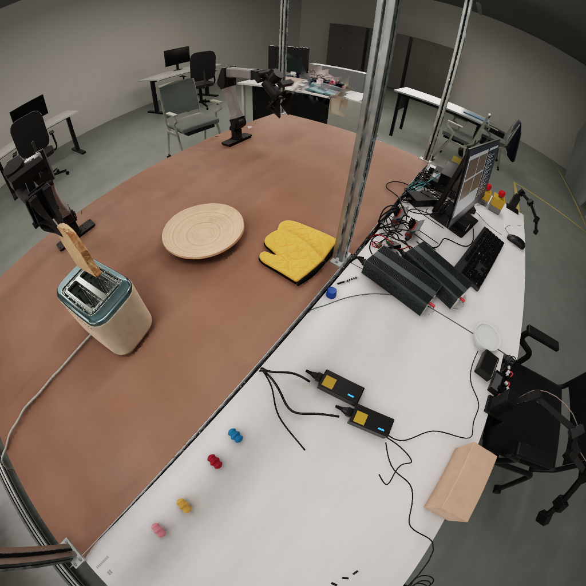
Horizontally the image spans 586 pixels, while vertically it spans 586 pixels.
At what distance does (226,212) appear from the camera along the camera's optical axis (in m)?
1.023

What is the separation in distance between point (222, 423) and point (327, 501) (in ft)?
1.001

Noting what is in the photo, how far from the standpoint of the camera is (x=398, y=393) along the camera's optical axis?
67.8cm

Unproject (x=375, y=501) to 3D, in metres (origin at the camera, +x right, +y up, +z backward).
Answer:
(0.186, -0.473, -0.510)

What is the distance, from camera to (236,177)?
4.110 ft

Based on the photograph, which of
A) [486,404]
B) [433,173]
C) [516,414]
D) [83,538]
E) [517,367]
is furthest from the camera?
[433,173]

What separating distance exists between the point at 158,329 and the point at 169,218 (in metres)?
0.515

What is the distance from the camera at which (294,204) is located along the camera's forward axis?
1126 millimetres

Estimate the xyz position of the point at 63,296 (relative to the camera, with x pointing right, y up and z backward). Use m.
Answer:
(-0.605, -0.008, -0.583)

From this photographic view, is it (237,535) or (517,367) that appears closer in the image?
(237,535)

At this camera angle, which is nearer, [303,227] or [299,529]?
[299,529]

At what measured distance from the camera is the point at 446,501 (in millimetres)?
430

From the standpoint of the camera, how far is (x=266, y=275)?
886 millimetres

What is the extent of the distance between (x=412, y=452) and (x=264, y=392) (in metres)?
0.400

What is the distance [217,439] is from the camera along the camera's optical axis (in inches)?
23.23

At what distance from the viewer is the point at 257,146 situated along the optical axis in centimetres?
148.4

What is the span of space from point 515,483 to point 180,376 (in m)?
1.529
